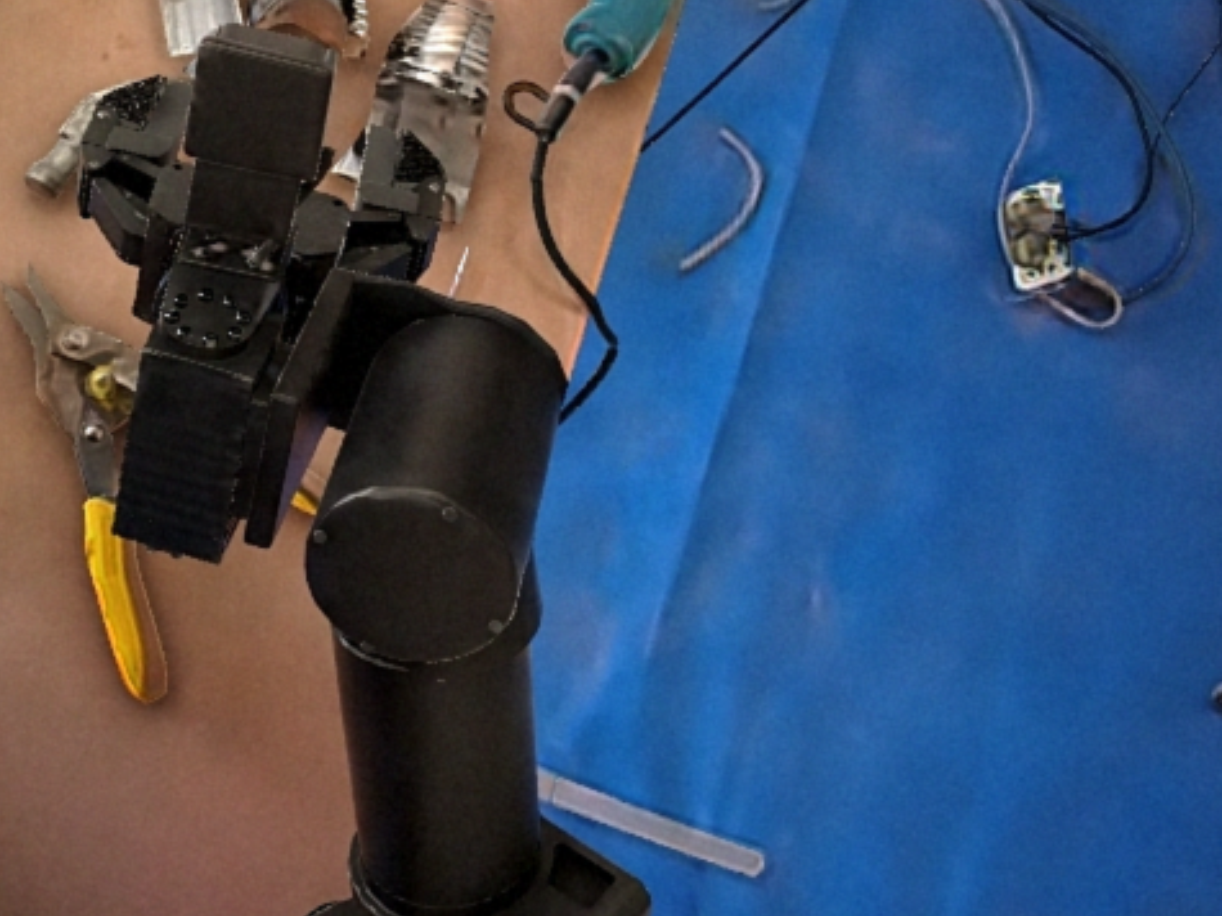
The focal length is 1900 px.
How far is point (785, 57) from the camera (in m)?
2.026
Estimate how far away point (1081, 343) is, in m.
1.955
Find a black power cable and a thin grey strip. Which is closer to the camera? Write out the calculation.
Black power cable: at (544, 232), depth ≈ 108.0 cm
Thin grey strip: at (580, 806), depth ≈ 167.8 cm
Comparison: 108.0 < 167.8
Answer: black power cable
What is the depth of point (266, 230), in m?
0.699
